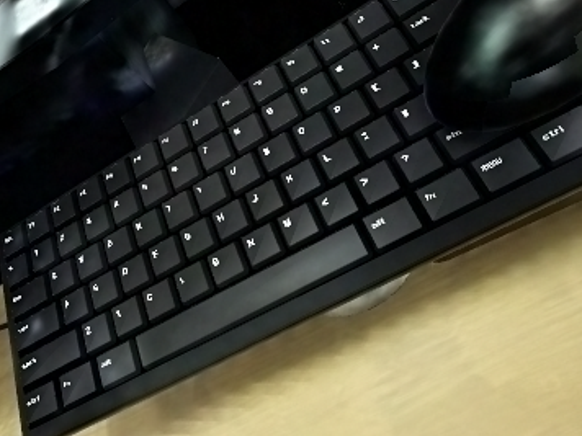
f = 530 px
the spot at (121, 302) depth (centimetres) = 26
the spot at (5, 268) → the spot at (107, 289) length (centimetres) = 8
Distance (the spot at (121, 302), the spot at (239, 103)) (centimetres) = 12
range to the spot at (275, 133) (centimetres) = 26
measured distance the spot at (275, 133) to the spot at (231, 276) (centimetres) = 7
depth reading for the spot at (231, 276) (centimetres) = 24
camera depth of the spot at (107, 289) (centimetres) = 26
